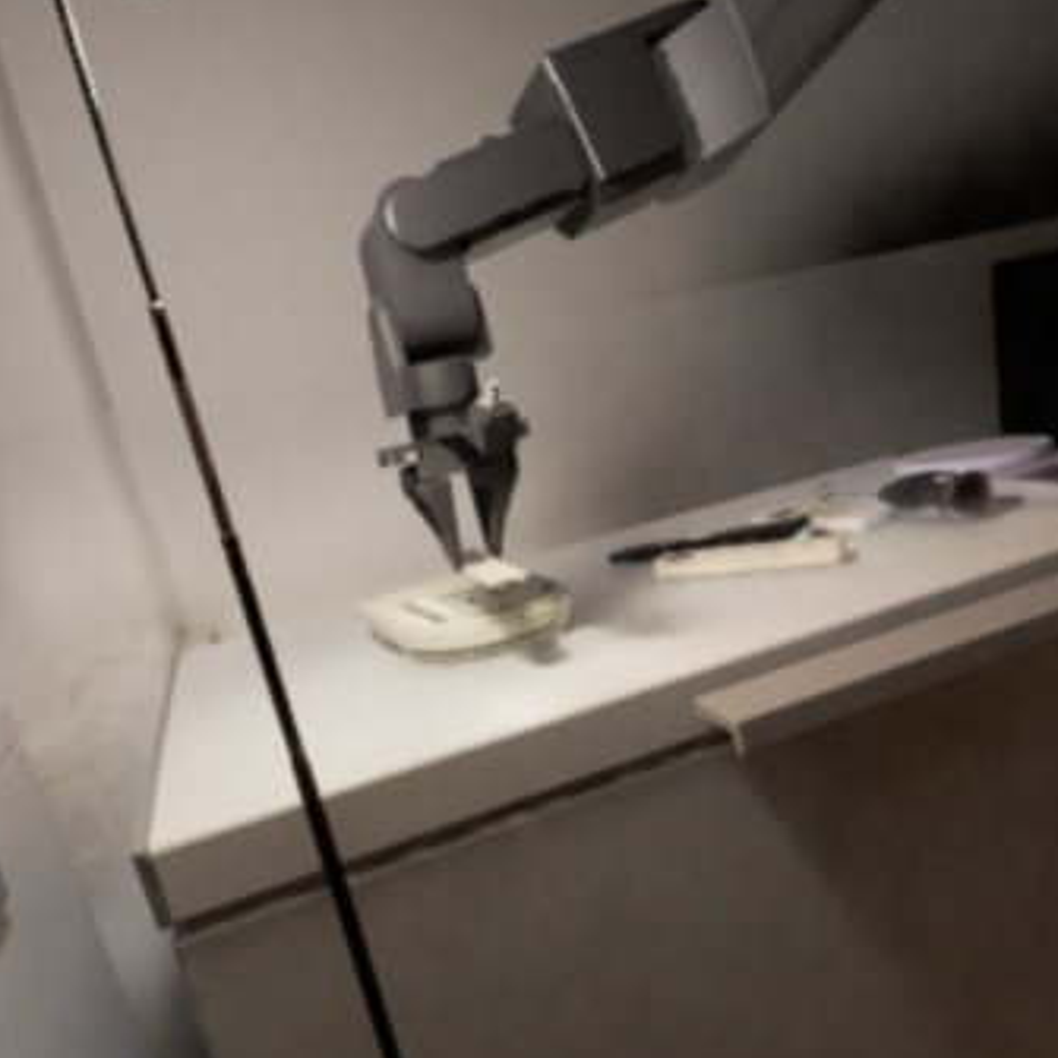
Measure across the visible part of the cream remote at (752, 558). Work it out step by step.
Physical size: about 16.9 cm
Opposite edges: (654, 569), (846, 548)
Size in pixels = sqrt((846 - 654)^2 + (569 - 548)^2) = 193 px
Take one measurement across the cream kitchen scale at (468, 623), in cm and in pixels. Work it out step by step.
Physical size: about 16.3 cm
Opposite edges: (387, 637), (567, 592)
Size in pixels = sqrt((567 - 387)^2 + (637 - 592)^2) = 186 px
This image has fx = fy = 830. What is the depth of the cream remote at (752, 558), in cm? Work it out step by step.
Depth = focal length * physical size / size in pixels = 830 * 16.9 / 193 = 72.7 cm
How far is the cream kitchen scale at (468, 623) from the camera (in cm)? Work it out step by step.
Depth = focal length * physical size / size in pixels = 830 * 16.3 / 186 = 72.7 cm
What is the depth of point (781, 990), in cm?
62.7
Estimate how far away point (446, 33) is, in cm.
110.3
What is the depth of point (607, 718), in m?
0.535
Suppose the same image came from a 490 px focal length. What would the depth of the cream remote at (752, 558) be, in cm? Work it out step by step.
Depth = focal length * physical size / size in pixels = 490 * 16.9 / 193 = 42.9 cm
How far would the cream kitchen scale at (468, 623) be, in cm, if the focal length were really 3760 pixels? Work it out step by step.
Depth = focal length * physical size / size in pixels = 3760 * 16.3 / 186 = 329.5 cm
